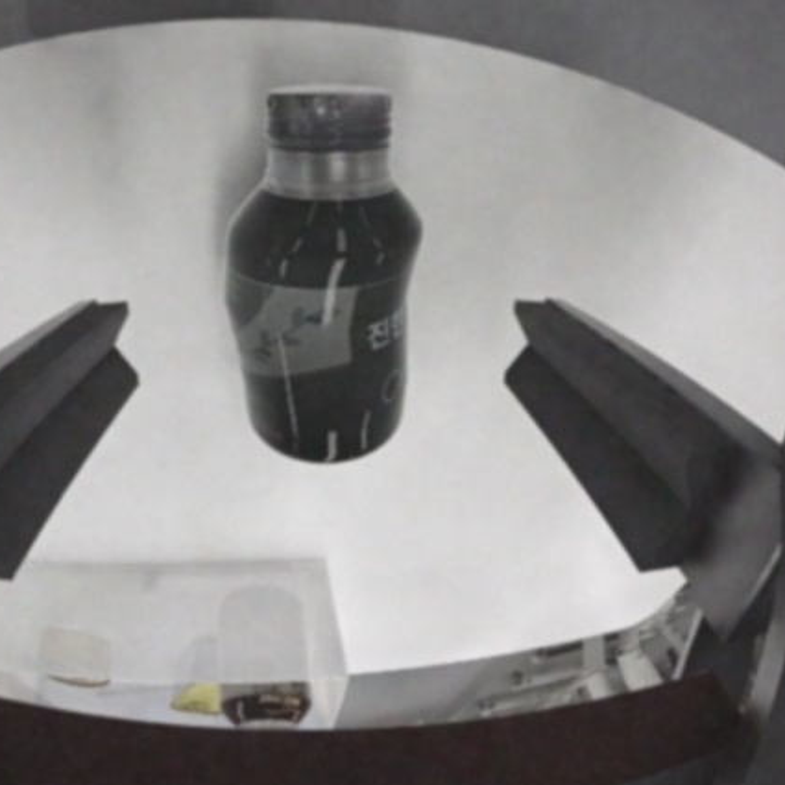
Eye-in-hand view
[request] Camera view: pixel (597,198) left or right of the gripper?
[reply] right
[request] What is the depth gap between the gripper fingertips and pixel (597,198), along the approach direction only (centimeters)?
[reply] roughly 9.7 centimeters
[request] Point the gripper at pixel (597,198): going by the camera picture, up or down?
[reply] up
